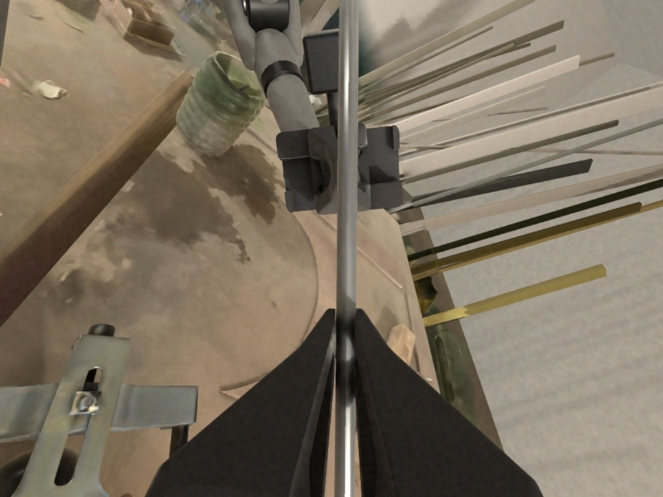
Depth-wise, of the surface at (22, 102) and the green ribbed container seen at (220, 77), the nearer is the green ribbed container seen at (220, 77).
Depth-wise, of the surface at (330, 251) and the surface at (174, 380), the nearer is the surface at (174, 380).
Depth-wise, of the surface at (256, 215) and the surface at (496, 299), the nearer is the surface at (256, 215).
